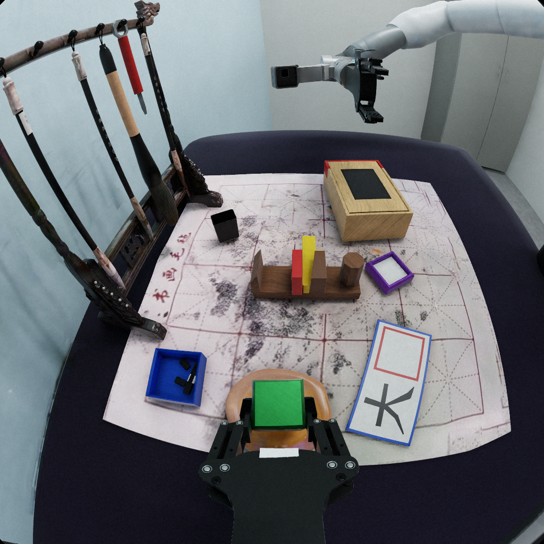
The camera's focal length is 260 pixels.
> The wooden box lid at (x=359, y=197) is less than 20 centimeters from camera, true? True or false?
False
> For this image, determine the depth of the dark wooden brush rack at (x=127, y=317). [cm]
About 28.4 centimeters
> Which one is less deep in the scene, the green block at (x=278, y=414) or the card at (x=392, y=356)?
The green block
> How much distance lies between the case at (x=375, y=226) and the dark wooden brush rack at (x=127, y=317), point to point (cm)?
About 35.5 centimeters
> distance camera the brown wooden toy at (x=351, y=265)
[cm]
About 28.7 centimeters
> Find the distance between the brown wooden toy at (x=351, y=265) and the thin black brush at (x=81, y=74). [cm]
About 35.1 centimeters
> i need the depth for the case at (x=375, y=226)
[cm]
About 35.4 centimeters
